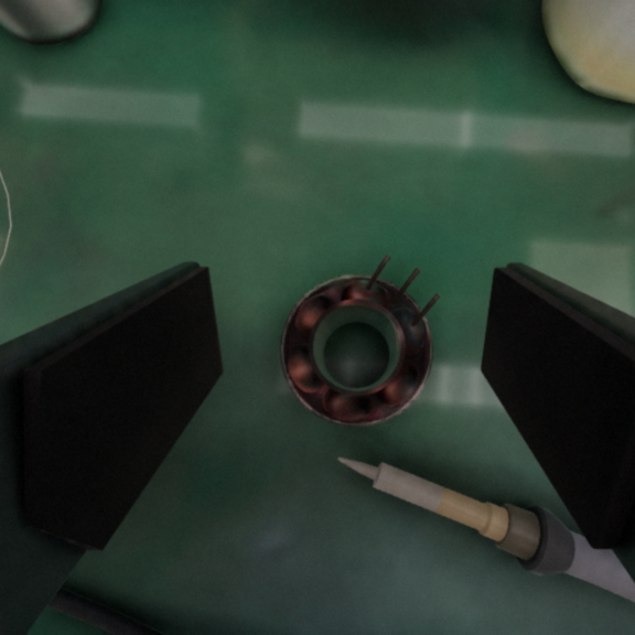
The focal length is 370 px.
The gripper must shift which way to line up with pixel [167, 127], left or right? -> Left.
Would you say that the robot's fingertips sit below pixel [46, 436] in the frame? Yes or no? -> No.
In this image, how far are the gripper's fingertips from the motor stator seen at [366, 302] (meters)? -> Roughly 0.014 m.
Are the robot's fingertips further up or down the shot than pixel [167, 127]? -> Down.
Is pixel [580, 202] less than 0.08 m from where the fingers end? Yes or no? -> No.
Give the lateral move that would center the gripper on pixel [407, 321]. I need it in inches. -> 0.6 in right.
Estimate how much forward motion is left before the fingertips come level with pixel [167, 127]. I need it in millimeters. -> Roughly 88 mm.
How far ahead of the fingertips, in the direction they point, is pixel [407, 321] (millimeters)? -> Roughly 14 mm.
